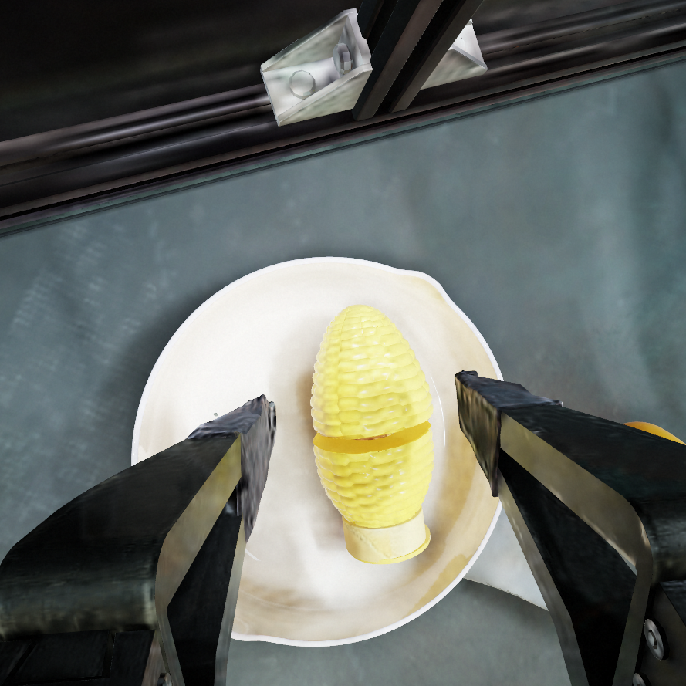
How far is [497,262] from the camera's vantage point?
227 millimetres

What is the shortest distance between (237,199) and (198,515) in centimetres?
13.8

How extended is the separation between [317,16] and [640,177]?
152mm

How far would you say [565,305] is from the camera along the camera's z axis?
23.2 centimetres

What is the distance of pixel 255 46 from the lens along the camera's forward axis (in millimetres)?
175

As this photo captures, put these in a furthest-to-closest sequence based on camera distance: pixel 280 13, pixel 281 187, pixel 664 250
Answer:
pixel 664 250 > pixel 281 187 > pixel 280 13

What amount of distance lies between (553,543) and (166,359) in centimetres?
11.4

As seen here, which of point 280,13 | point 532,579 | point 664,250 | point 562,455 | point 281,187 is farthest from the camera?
point 664,250

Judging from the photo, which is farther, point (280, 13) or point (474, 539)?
point (474, 539)

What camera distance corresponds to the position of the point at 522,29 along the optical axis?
8.35 inches

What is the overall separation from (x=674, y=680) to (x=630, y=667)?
0.039ft

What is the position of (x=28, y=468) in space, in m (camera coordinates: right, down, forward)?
(-0.101, 0.040, 0.194)

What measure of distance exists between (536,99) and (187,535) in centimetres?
21.5

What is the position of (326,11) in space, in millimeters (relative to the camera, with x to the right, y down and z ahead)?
(-5, -94, 166)

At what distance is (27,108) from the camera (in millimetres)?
178

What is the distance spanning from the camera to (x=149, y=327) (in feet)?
0.664

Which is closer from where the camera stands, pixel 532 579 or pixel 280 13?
pixel 280 13

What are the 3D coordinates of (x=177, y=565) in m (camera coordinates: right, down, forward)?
(-0.024, 0.032, 0.086)

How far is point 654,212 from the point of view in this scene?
0.241m

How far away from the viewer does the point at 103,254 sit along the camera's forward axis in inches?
7.88

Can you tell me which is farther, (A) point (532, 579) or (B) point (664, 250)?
(B) point (664, 250)

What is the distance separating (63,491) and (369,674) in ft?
0.402

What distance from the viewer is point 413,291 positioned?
0.194 m
